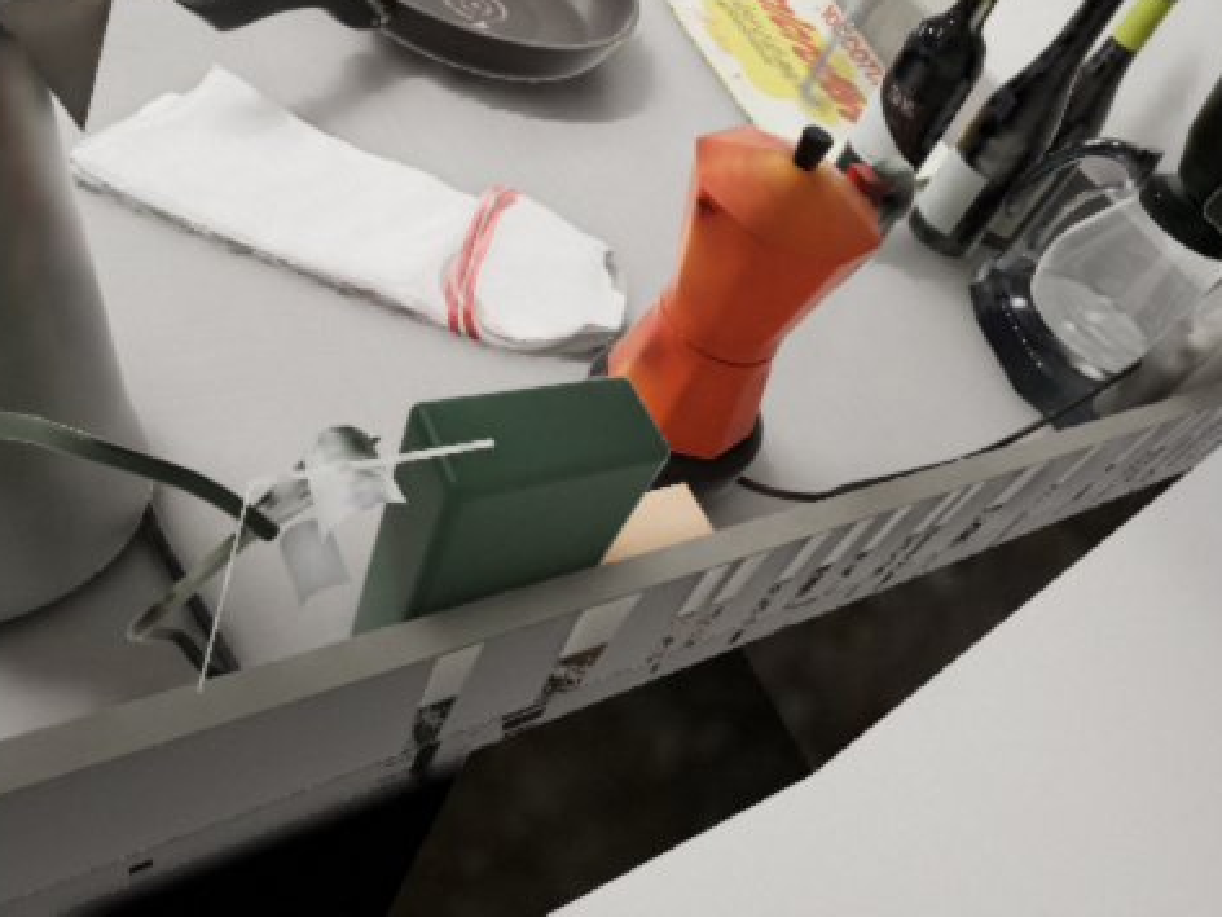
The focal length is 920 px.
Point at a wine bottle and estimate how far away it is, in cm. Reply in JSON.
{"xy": [1029, 112], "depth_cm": 85.4}
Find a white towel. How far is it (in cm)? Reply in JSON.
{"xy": [477, 288], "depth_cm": 64.6}
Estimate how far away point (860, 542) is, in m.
0.56
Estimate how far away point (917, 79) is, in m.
0.78
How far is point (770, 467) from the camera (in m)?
0.67
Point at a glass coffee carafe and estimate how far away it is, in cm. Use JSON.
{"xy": [1135, 242], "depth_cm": 79.3}
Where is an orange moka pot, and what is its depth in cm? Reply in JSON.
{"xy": [752, 260], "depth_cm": 46.1}
